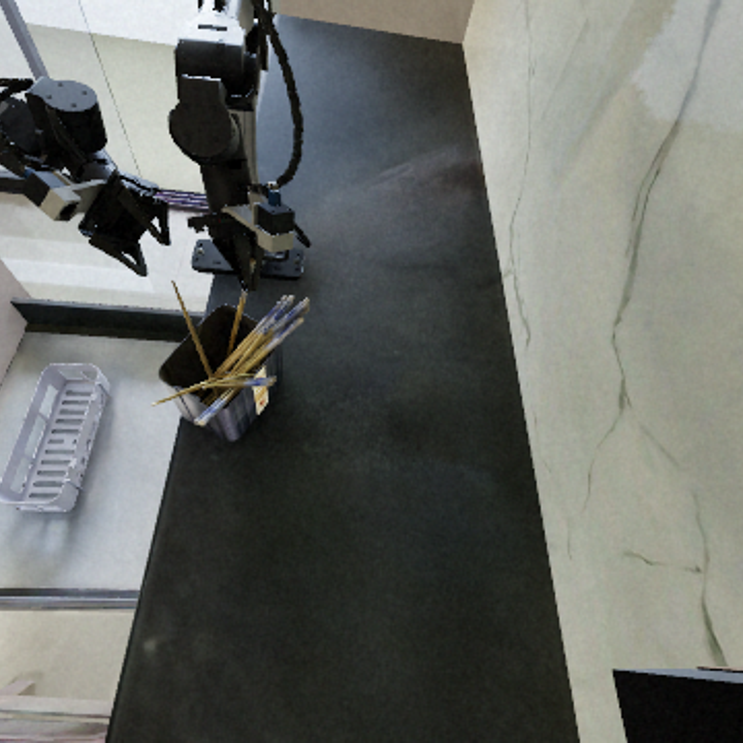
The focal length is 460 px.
How much does the slotted plastic tray located at column 67, row 494 measure along its longest side?
0.270 m

Estimate how far from the lens the slotted plastic tray located at column 67, row 494 is.
0.773 m

